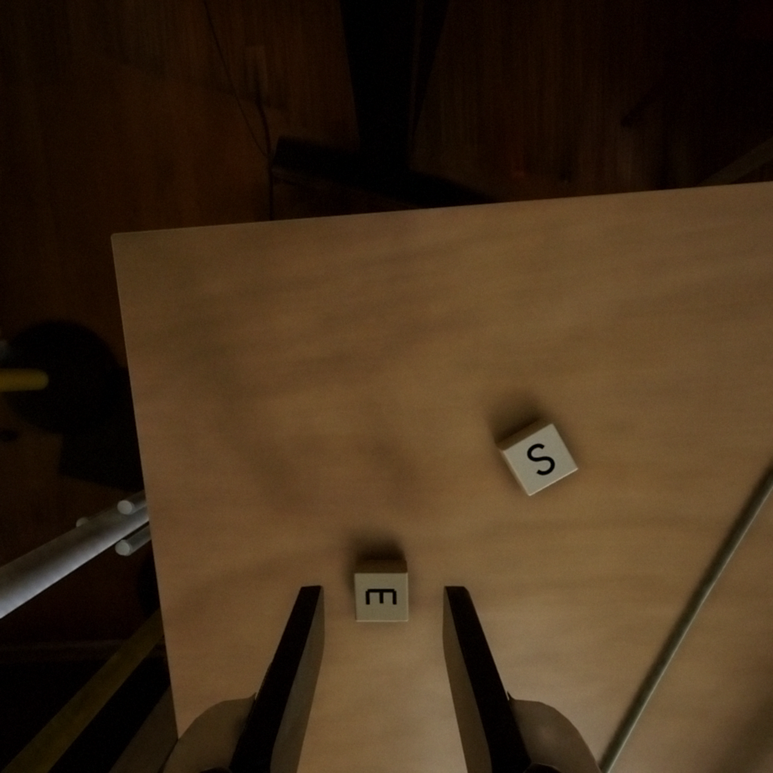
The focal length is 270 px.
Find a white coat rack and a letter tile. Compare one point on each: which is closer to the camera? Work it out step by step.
White coat rack: pixel (21, 578), depth ≈ 23.1 cm
Letter tile: pixel (380, 605), depth ≈ 9.3 cm
Depths: 9.3 < 23.1
Answer: letter tile
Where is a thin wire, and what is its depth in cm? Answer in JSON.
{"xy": [748, 520], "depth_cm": 9.3}
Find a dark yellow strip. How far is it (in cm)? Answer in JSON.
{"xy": [124, 657], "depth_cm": 64.2}
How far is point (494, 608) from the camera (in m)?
0.099
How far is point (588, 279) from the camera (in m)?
0.090
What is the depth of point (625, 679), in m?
0.101
